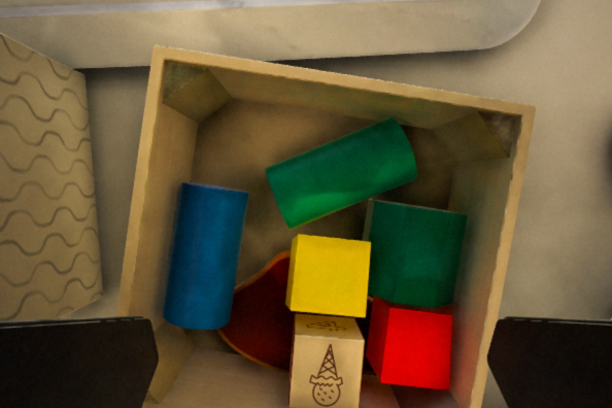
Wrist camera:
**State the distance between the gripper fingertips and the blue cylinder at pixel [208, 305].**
10 cm

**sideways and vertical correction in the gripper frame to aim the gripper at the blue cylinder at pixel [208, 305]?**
left by 4 cm, down by 6 cm

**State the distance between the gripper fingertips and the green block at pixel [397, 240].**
9 cm

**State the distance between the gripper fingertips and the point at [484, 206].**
10 cm

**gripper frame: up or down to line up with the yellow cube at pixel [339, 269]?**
down

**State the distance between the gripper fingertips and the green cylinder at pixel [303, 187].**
9 cm

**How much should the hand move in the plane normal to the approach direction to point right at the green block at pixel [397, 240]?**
right by 3 cm, down by 3 cm

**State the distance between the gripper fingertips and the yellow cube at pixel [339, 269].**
8 cm

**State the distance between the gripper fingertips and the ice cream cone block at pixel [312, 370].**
9 cm

